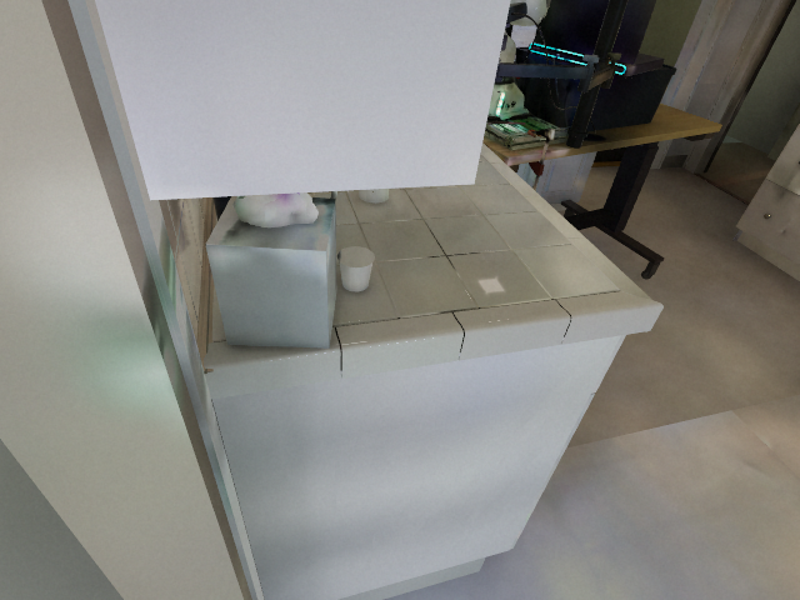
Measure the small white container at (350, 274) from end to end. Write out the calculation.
Actual span ~ 6.1 cm
Edges: (356, 246), (356, 291)
Span in the image = 291 - 246 = 45 px
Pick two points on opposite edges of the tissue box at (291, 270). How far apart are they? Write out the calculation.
Actual span ~ 14.0 cm
Edges: (211, 270), (336, 270)
Span in the image = 336 - 211 = 125 px
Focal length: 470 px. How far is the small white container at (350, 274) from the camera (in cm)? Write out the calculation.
Distance = focal length * actual span / span in the image = 470 * 6.1 / 45 = 63.7 cm
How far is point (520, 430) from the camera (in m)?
0.816
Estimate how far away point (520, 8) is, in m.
1.005
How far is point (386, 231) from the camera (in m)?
0.763
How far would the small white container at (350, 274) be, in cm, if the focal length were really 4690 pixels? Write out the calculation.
Distance = focal length * actual span / span in the image = 4690 * 6.1 / 45 = 635.8 cm
